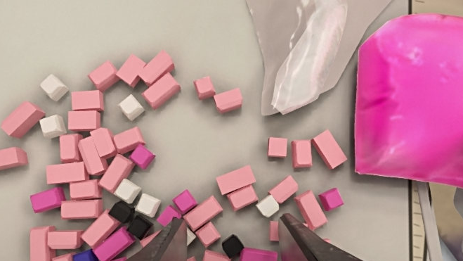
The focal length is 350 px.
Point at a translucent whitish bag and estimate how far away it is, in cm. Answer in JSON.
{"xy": [303, 34], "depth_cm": 15.1}
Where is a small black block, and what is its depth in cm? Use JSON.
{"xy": [235, 245], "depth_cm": 15.4}
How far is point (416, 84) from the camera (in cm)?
14.8
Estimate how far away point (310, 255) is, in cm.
9.8
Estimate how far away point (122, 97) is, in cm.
16.7
